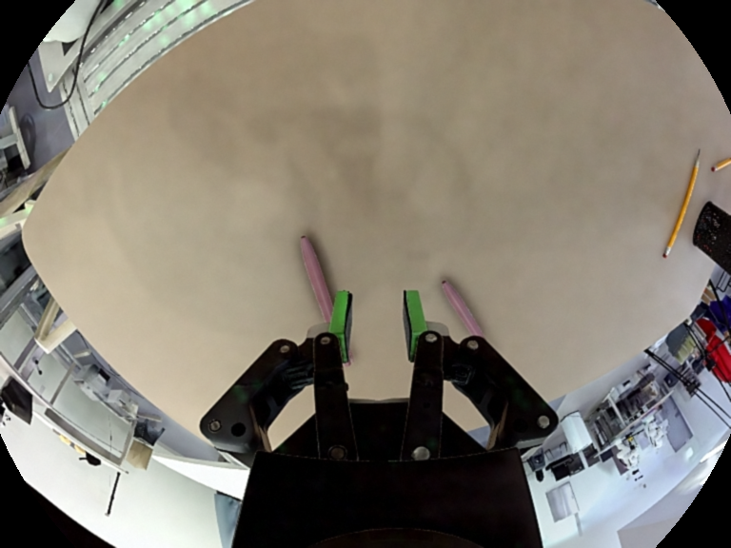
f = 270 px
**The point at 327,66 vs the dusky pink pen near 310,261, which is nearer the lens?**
the point at 327,66

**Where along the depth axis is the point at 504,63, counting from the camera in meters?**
about 0.125 metres

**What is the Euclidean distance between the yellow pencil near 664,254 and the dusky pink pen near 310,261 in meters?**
about 0.449 metres

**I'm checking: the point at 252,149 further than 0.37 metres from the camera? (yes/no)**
no

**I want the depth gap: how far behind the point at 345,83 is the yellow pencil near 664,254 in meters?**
about 0.078 metres

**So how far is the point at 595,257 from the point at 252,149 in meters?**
about 0.323 metres

